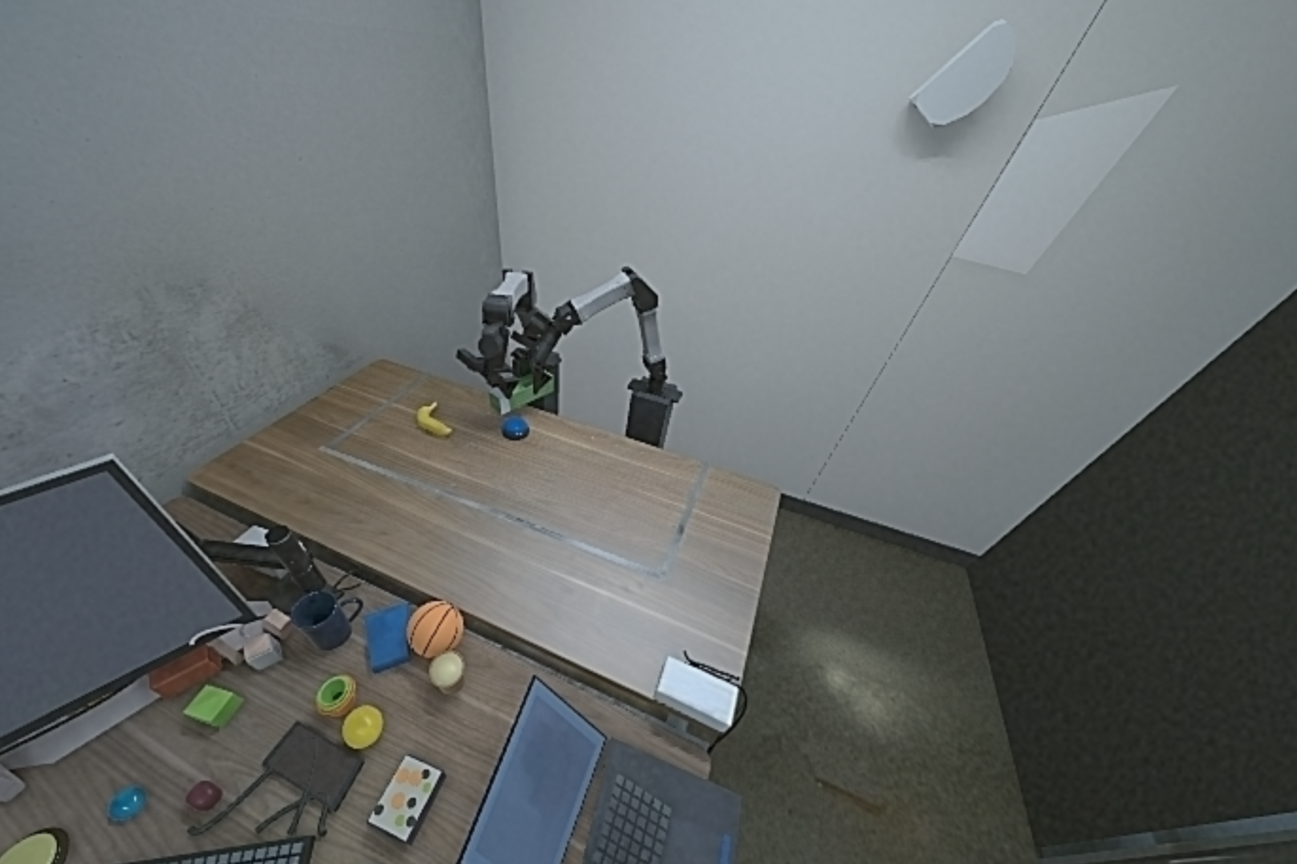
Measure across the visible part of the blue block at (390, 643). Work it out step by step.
Actual span ≈ 12.7 cm
Edge pixels: (386, 609), (394, 667)
Span in pixels = √((394 - 386)² + (667 - 609)²) = 59 px
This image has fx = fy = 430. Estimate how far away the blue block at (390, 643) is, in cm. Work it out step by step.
Distance from the camera = focal length · actual span / span in pixels = 430 · 12.7 / 59 = 92.6 cm
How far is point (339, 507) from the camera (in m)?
1.12
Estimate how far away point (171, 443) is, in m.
1.13
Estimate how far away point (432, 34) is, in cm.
141.7
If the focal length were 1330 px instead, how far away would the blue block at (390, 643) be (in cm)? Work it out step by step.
Distance from the camera = focal length · actual span / span in pixels = 1330 · 12.7 / 59 = 286.3 cm
